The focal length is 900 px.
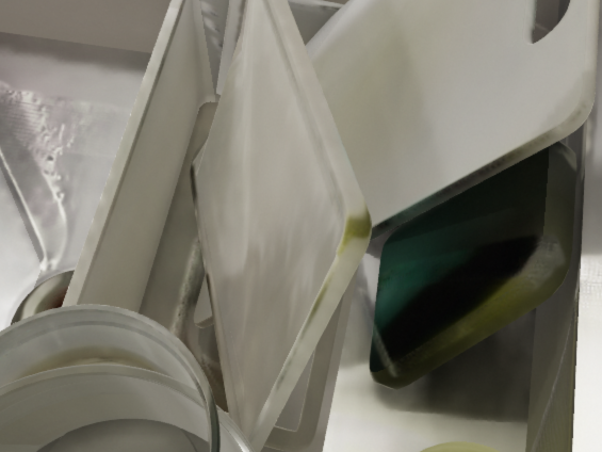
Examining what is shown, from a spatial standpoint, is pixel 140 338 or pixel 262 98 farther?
pixel 262 98

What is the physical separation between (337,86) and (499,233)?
0.23m

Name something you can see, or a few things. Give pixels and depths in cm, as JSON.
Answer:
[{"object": "clear tub", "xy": [46, 408], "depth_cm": 49.8}, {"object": "off-white rectangular tray", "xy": [276, 299], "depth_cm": 50.2}]

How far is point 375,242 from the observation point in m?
0.50

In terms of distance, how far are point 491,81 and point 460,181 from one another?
0.06 meters

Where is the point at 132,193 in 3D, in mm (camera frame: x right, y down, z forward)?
(-119, -23, 635)

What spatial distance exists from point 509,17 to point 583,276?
0.471 ft

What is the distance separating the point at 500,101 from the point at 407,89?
101 mm

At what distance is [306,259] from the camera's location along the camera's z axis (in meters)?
0.47

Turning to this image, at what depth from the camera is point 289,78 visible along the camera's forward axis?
1.778 ft

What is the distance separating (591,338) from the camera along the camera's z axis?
0.37 m

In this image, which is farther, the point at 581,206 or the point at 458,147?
the point at 458,147

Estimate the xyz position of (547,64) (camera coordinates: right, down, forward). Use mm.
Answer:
(110, -72, 406)

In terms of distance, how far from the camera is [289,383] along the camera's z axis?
45.8 cm

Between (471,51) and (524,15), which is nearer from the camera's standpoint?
(524,15)

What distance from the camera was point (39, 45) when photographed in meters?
0.81

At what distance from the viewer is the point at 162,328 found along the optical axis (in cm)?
46.0

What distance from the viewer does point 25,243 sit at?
0.73 meters
